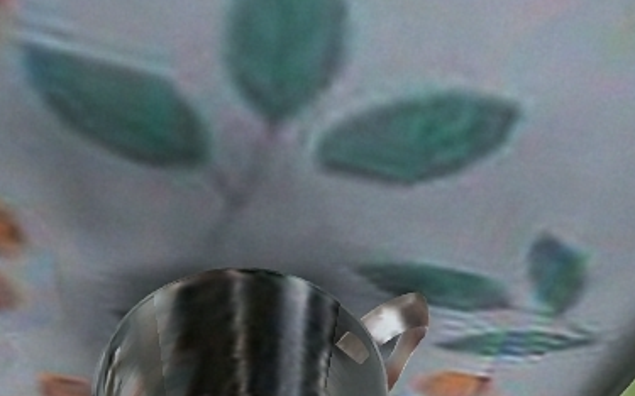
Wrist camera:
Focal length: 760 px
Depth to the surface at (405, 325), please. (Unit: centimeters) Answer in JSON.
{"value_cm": 20.7}
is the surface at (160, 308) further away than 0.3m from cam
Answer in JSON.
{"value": false}
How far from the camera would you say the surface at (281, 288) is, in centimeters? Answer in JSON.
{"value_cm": 21.6}
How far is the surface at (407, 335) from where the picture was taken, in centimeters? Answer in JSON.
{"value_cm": 22.5}
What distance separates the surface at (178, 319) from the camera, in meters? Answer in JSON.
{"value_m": 0.218}
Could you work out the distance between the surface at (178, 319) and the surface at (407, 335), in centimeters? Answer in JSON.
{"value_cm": 6.7}
